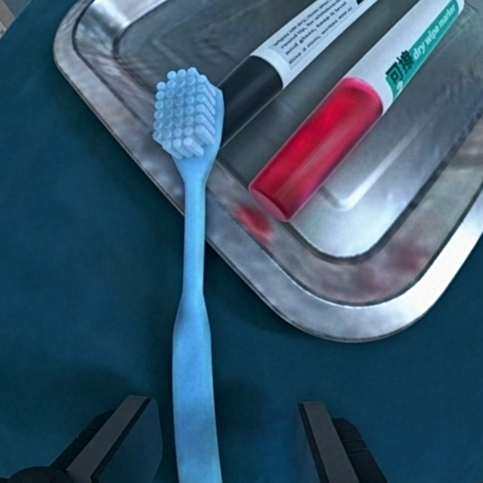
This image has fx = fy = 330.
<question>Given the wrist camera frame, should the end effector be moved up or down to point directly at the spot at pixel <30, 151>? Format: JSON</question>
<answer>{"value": "up"}</answer>
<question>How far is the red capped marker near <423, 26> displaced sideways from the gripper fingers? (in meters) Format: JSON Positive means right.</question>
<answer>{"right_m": 0.076}</answer>
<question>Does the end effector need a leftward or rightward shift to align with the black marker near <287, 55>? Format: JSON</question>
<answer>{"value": "right"}</answer>
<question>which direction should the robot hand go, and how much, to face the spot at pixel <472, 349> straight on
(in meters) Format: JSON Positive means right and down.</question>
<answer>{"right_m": 0.090, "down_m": -0.009}</answer>
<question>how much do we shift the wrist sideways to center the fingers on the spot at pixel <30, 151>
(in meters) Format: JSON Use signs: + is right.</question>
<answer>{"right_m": -0.086}</answer>
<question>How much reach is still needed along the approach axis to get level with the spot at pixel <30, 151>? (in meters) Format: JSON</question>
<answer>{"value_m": 0.040}</answer>
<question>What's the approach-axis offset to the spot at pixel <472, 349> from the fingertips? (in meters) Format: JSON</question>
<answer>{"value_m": 0.027}</answer>
